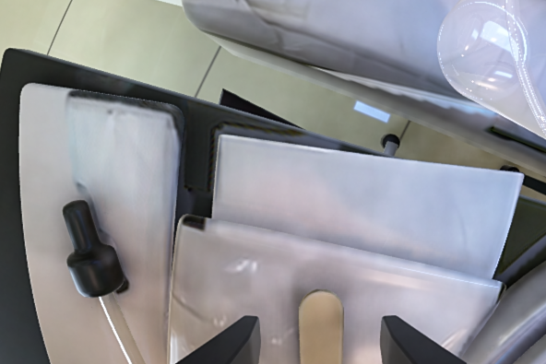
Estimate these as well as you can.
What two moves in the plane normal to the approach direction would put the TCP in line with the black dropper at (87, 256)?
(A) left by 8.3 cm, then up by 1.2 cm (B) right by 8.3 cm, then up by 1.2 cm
(A) left by 8.3 cm, then up by 1.2 cm
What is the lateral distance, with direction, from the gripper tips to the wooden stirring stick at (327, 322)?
Right by 0.2 cm
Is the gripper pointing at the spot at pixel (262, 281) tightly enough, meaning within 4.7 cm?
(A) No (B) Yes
(B) Yes
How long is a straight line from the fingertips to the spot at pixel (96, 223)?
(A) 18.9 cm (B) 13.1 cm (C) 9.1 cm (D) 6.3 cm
(C) 9.1 cm
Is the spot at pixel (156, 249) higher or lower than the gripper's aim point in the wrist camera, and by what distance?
Up by 1.3 cm
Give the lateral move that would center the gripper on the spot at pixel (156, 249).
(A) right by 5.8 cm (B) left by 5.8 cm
(B) left by 5.8 cm
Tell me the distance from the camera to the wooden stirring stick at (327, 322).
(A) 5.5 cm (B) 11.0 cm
(B) 11.0 cm
